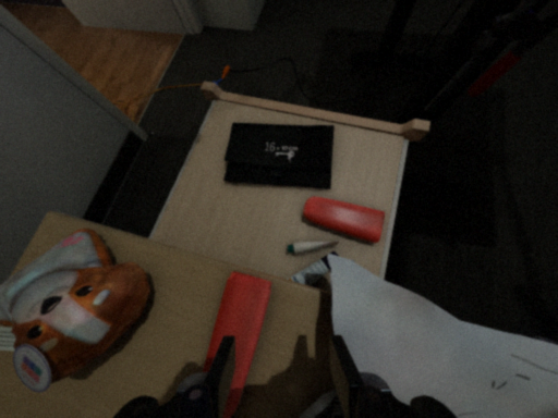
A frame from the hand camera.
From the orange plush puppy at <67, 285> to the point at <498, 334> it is 31.6 centimeters.
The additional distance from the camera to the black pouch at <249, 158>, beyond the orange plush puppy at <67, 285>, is 15.0 centimeters.
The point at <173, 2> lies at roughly 127.5 centimeters from the camera.
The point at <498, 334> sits 12.3 centimeters from the camera.
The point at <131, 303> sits 18.1 centimeters from the camera.
